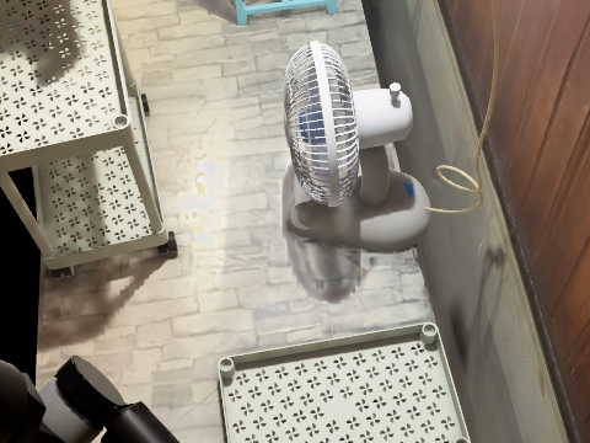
Question: What depth does the camera see the light blue rack at (240, 9) at?
Answer: That's 48.1 in.

Question: how far away is the white desk fan at (398, 207) from the camera in this shot
Answer: Its depth is about 40.4 in.

Question: Please estimate how far the surface at (348, 229) lies from the white perforated shelf tray at (271, 357).
Answer: Approximately 7.5 in.

Question: which one closer to camera, the surface at (16, 236) or the white perforated shelf tray at (271, 357)?
Answer: It looks like the white perforated shelf tray at (271, 357) is nearer.

